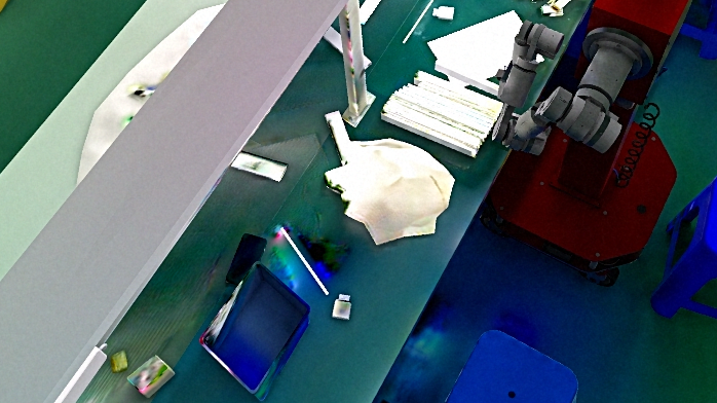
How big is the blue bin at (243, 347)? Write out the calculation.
Actual size ≈ 24.3 cm
Opposite edges: (229, 371), (289, 289)
Apparent size = sqrt((289 - 229)^2 + (371 - 289)^2) = 102 px
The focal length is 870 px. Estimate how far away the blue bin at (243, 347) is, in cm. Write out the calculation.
Distance from the camera = focal length * actual size / apparent size = 870 * 24.3 / 102 = 207.3 cm
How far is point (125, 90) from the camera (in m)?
1.87
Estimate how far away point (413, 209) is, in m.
2.24
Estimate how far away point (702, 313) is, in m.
2.71
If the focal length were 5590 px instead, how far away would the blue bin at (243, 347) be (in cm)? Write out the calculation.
Distance from the camera = focal length * actual size / apparent size = 5590 * 24.3 / 102 = 1331.7 cm
